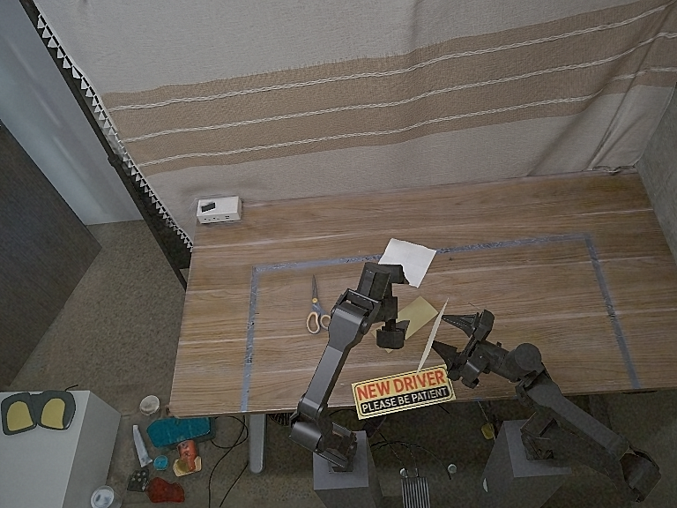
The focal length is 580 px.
Where along the depth axis is the red cloth seen at <158, 488>, counting from the camera? (Unit: m) Answer in JSON.
=> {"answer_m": 2.33}
Tell me if the small white box seen at <204, 212> is nearer to the camera than 4.6 metres. Answer in JSON.
=> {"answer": true}
The teal box seen at <163, 437> — depth? (Unit: m) Answer in JSON.
=> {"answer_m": 2.40}
Does the camera see the spot at <195, 195> from a shorter distance than the spot at <198, 18>? Answer in JSON.
=> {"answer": false}
Less than 1 metre between the lens and the spot at <214, 319>? Answer in JSON.
=> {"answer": false}
Next, the distance between the red cloth seen at <158, 488> and the teal box seen at <163, 437>. (Unit: m) Answer in JSON.
=> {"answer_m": 0.19}
The yellow new driver sticker seen at <435, 385> from the small white box seen at <204, 212>, distance? (Unit: m) Answer in JSON.
=> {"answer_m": 0.94}
